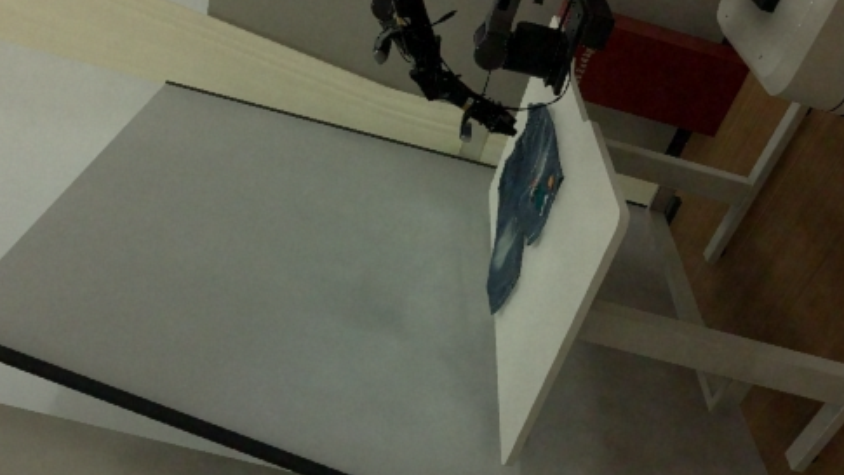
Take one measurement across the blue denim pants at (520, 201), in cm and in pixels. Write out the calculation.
Actual size ≈ 44.6 cm
Edge pixels: (486, 288), (553, 122)
Size in the image = sqrt((553 - 486)^2 + (288 - 122)^2) = 179 px
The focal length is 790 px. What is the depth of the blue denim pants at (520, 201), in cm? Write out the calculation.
Distance = focal length * actual size / size in the image = 790 * 44.6 / 179 = 196.8 cm
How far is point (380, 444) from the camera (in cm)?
161.6
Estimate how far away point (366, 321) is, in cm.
194.0
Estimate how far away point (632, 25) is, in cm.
265.7
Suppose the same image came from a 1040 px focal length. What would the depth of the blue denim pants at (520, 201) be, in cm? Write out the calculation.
Distance = focal length * actual size / size in the image = 1040 * 44.6 / 179 = 259.1 cm
